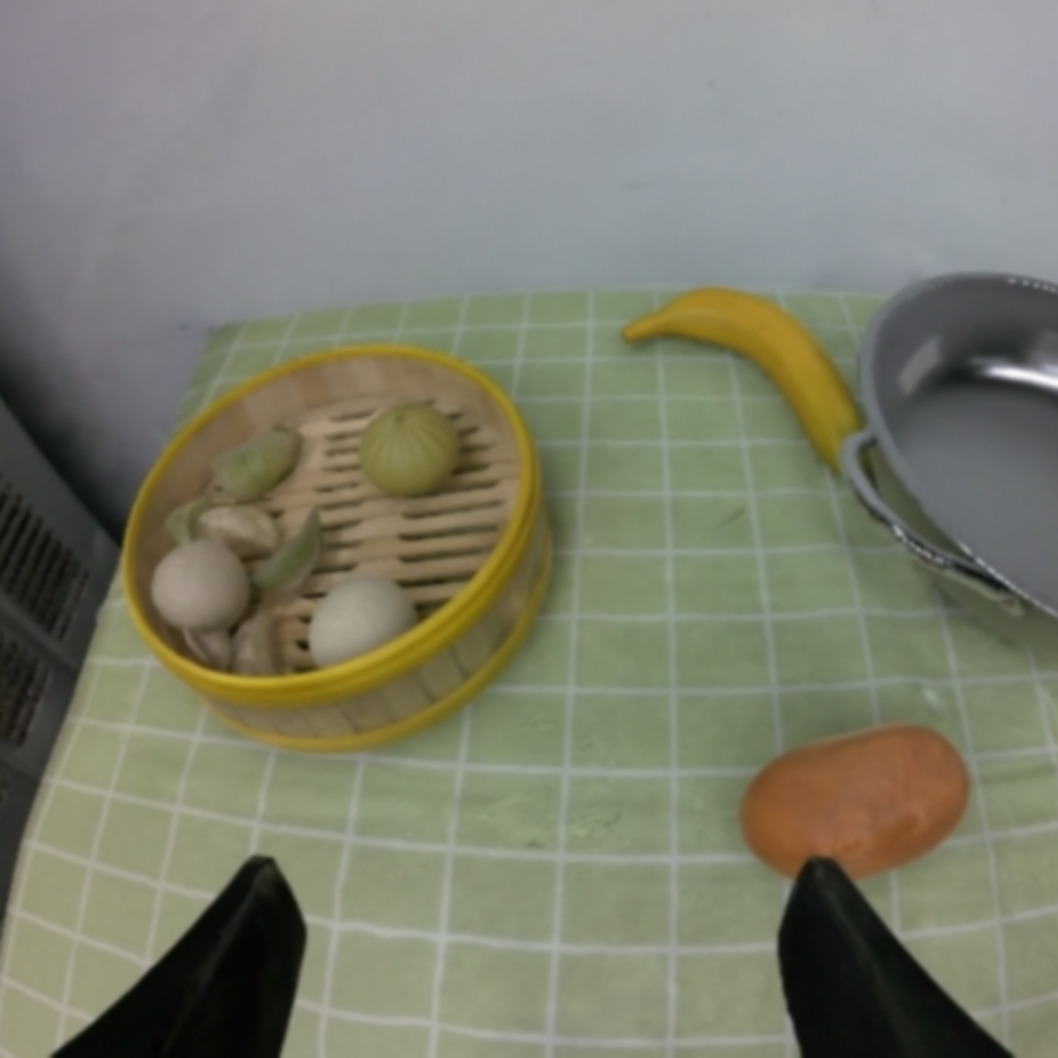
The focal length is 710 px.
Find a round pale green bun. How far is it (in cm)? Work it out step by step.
Pixel: (397, 444)
Edge pixels: (359, 449), (460, 449)
Apparent size = 460 - 359 = 101 px
Actual size ≈ 5.2 cm
Depth = focal length × actual size / apparent size = 710 × 5.2 / 101 = 36.6 cm
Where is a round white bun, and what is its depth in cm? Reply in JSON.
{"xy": [190, 596], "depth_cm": 29.4}
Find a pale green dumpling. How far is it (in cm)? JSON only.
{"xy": [247, 463], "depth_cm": 36.5}
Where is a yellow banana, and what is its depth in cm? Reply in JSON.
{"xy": [704, 307], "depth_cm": 44.5}
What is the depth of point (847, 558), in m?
0.354
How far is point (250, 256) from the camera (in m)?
0.496
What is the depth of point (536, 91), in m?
0.398
